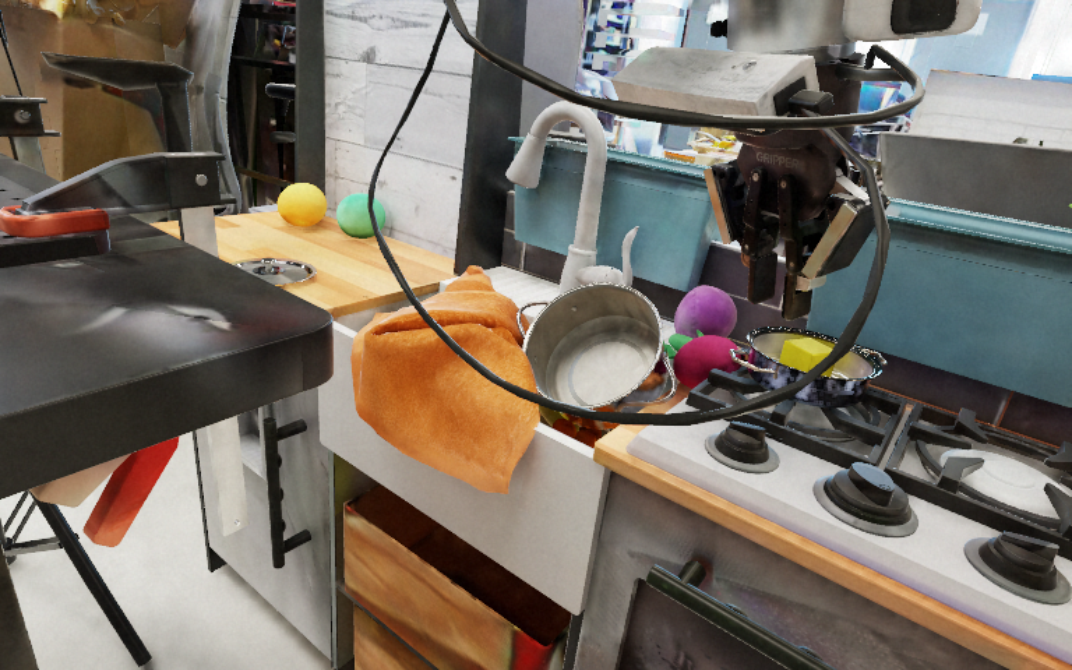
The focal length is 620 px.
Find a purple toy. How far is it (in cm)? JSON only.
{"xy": [708, 316], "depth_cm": 60.5}
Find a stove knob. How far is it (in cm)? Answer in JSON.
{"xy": [877, 503], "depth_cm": 37.0}
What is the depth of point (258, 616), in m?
0.967
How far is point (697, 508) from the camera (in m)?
0.410
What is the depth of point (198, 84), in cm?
143.7
